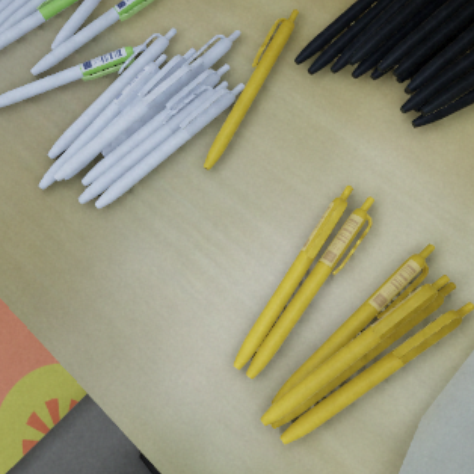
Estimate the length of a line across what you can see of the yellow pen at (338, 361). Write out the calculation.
Actual span: about 14.5 cm
Edges: (262, 422), (448, 276)
Apparent span = sqrt((448 - 262)^2 + (422 - 276)^2) = 236 px
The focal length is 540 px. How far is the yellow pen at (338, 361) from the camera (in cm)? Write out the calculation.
Depth = focal length * actual span / apparent span = 540 * 14.5 / 236 = 33.2 cm
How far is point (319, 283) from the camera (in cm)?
35.6
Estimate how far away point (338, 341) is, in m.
0.34
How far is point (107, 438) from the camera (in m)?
0.88
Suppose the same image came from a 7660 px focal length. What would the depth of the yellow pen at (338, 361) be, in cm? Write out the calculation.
Depth = focal length * actual span / apparent span = 7660 * 14.5 / 236 = 470.6 cm
